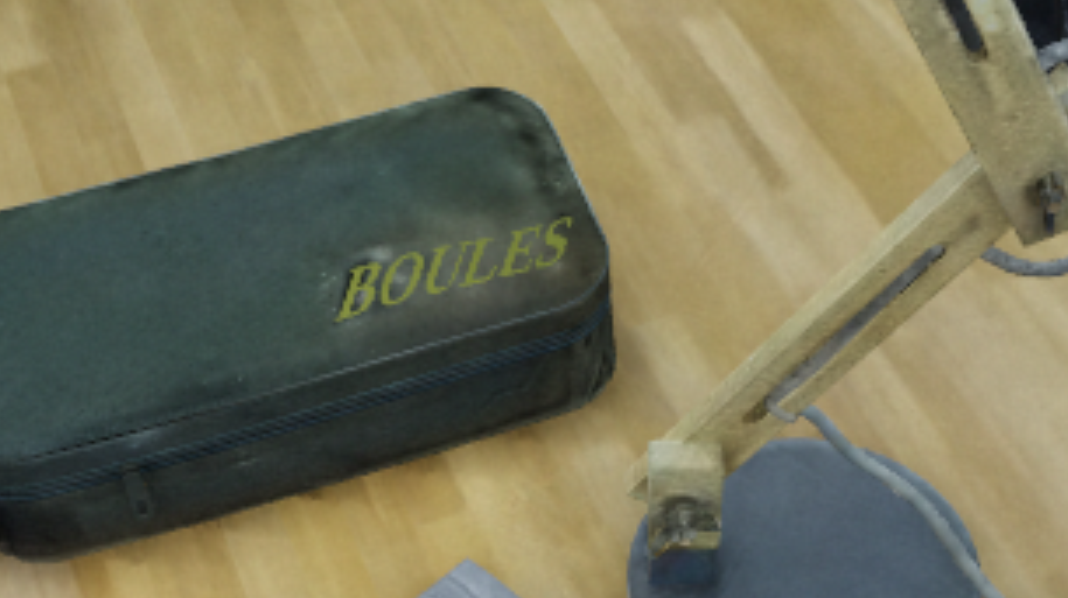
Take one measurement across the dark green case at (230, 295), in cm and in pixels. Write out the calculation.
Real size ≈ 16.8 cm
Edges: (195, 161), (283, 499)
Size in the image = √((283 - 195)² + (499 - 161)²) = 349 px
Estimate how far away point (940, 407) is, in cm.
85.3
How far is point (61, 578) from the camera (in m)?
0.820
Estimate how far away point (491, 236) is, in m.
0.827
